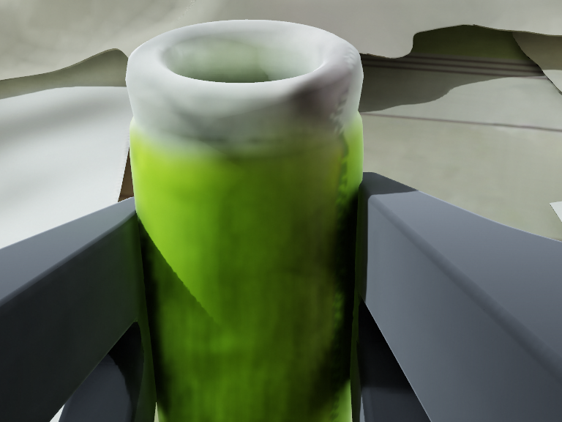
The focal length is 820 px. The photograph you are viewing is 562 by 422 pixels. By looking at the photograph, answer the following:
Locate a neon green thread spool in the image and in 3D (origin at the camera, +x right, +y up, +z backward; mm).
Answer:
(271, 99), at (-1, 9, -63)

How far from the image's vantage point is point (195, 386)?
0.255ft

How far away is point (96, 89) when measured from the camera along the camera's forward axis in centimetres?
27.8

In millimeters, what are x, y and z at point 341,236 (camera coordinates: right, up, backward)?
(5, -2, -73)

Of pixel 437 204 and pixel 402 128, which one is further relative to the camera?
pixel 402 128

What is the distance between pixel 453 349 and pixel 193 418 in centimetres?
4.6

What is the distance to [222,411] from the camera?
0.08 meters

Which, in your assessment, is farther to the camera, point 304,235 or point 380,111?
point 380,111

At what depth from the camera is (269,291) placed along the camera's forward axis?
0.07 m

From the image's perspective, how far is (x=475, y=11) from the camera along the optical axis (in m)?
0.28

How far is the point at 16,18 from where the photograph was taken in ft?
0.95

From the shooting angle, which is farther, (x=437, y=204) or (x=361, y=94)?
(x=361, y=94)

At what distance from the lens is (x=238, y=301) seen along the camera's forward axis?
7.1 centimetres

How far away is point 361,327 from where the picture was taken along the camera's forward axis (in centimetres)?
7.6

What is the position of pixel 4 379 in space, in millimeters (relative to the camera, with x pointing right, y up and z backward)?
(-15, -9, -45)

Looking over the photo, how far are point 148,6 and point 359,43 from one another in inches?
2.92

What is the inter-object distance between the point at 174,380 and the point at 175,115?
0.03 metres

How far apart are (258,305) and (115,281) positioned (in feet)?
0.04
